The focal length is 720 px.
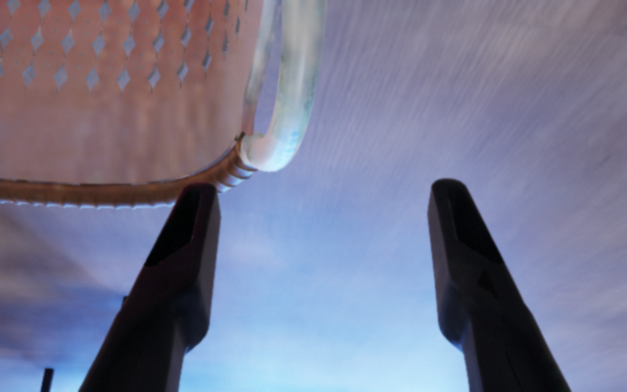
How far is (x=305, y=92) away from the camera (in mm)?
162

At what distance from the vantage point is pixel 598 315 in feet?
3.07

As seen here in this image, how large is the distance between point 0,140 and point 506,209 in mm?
465

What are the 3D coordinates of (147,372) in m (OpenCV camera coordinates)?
(-0.023, 0.025, 0.102)

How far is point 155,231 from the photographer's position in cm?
73.4

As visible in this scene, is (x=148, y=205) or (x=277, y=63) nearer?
(x=148, y=205)

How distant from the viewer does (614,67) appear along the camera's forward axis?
437 mm

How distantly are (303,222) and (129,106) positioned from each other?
0.42 meters

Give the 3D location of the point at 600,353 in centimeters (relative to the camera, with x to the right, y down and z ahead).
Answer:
(44.9, 24.7, 113.4)

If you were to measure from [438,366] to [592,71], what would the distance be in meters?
0.93

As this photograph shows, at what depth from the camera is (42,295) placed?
97.8cm

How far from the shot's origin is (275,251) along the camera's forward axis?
770mm

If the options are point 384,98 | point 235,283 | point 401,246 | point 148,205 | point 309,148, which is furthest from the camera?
point 235,283

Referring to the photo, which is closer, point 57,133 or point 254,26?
point 254,26

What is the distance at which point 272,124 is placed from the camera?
17.8 centimetres

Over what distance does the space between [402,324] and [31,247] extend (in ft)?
1.68

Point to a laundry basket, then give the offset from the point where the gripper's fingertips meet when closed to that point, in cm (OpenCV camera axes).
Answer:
(195,120), offset (-4.4, -3.2, 13.1)

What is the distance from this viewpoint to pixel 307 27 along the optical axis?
148mm
